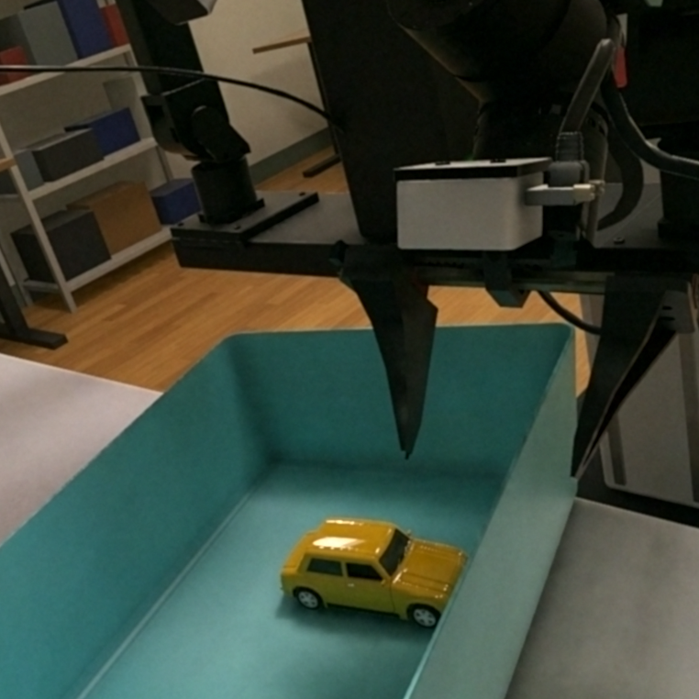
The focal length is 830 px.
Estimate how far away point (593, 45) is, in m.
0.344
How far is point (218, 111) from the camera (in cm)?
82.7
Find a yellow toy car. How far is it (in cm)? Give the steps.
Location: (381, 555)
Edge pixels: (366, 612), (381, 522)
Span in pixels = √((381 - 366)² + (612 - 522)²) = 91 px
Physical span ≈ 4.9 cm
Distance from the camera = focal length · physical span / span in pixels = 830 · 4.9 / 91 = 44.7 cm
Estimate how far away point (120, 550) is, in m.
0.503
